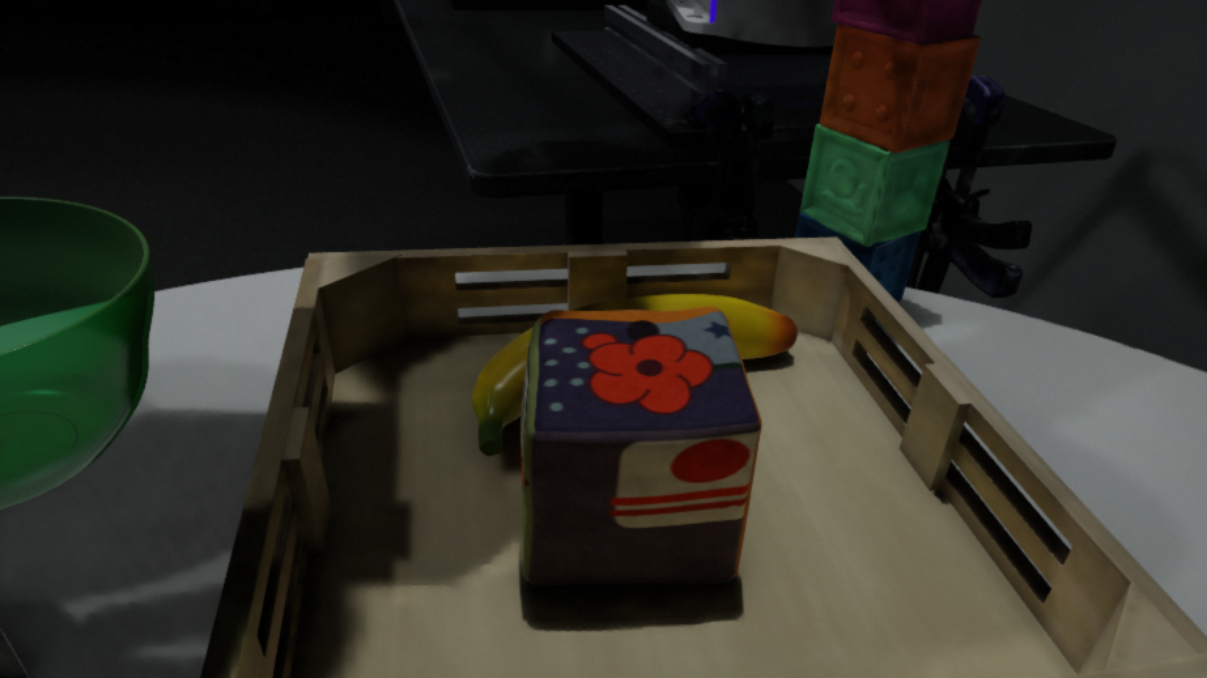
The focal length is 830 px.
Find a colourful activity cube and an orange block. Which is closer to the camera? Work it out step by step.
Colourful activity cube: pixel (640, 431), depth ≈ 26.6 cm
Orange block: pixel (875, 92), depth ≈ 43.4 cm
Comparison: 26.6 < 43.4
Closer to the camera: colourful activity cube
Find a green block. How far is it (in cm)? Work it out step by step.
Position in the image: (874, 212)
Edges: (807, 175), (934, 198)
Size in the image = √((934 - 807)² + (198 - 175)²) = 129 px
Physical size ≈ 7.5 cm
Depth = focal length · physical size / size in the image = 830 · 7.5 / 129 = 48.3 cm
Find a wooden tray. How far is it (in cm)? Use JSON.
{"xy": [327, 677], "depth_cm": 26.9}
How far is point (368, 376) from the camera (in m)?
0.407
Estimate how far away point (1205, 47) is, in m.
1.382
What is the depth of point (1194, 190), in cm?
143.3
